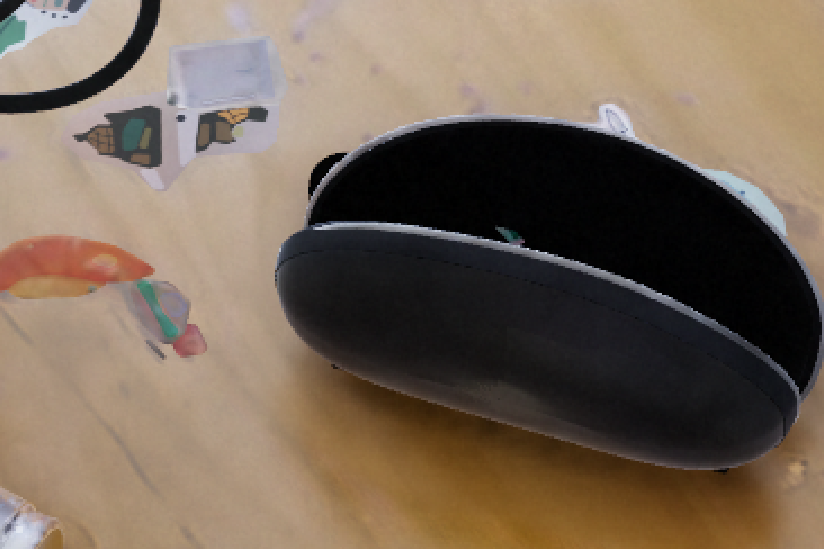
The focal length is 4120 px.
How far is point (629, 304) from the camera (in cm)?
118.0
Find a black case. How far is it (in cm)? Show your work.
Location: (699, 291)
Edges: (308, 205), (823, 353)
Size in the image = √((823 − 308)² + (353 − 205)²) = 536 px
Physical size ≈ 16.4 cm
Distance = focal length × physical size / size in the image = 4120 × 16.4 / 536 = 126.1 cm
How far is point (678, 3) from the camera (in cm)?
134.7
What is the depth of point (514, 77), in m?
1.328
